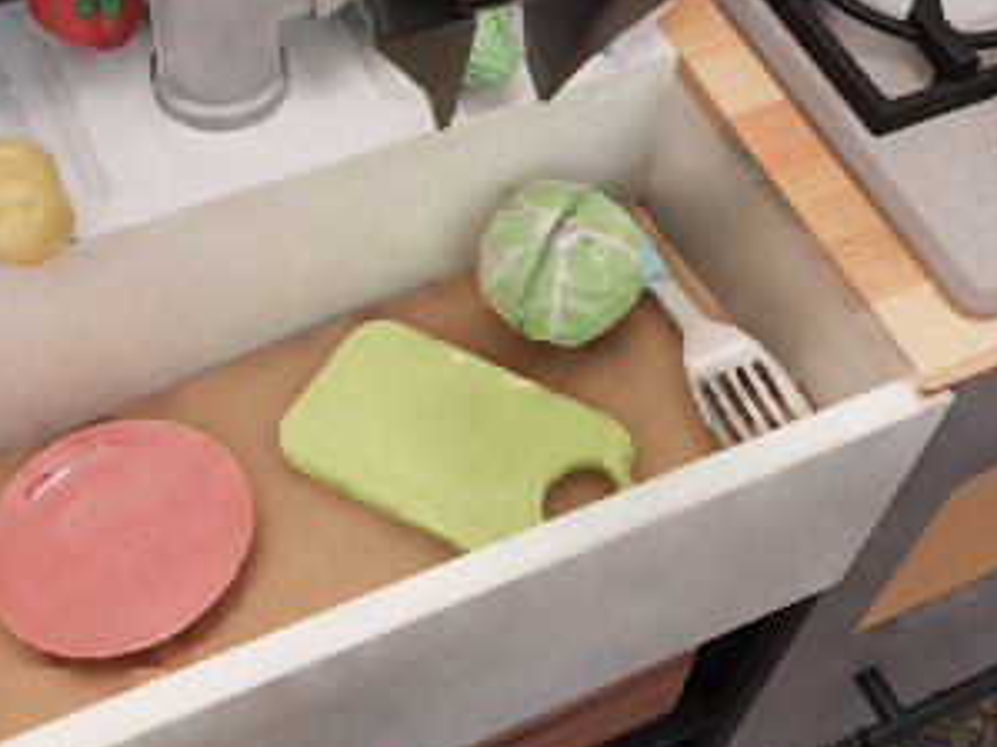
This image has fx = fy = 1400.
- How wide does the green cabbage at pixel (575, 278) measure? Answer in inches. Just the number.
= 2.3
